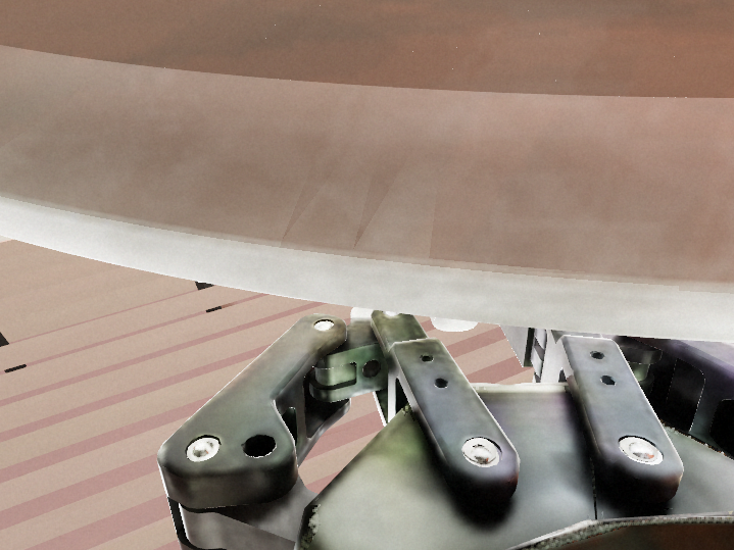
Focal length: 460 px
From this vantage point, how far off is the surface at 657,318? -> Roughly 6.5 centimetres.
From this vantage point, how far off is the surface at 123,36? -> Roughly 11.7 centimetres.
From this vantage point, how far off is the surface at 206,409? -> Roughly 9.0 centimetres.
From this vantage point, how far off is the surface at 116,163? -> Roughly 8.2 centimetres.
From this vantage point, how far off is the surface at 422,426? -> Roughly 8.4 centimetres.
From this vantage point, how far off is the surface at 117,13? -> Roughly 13.4 centimetres.
